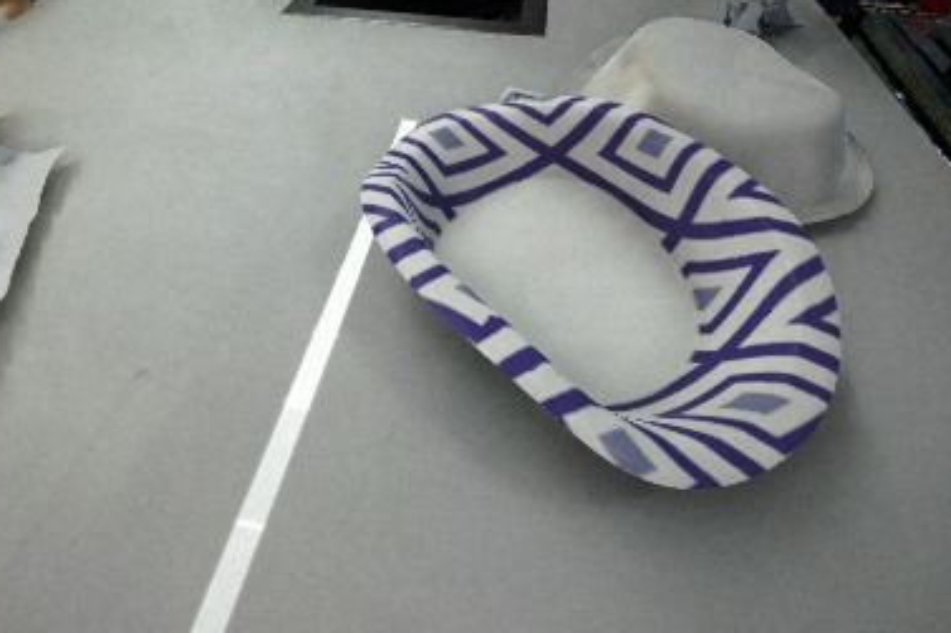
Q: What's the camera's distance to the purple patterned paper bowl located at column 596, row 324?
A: 16.8 centimeters
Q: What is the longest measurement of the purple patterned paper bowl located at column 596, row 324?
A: 16.9 centimeters
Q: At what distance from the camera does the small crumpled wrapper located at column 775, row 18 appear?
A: 31.3 centimeters
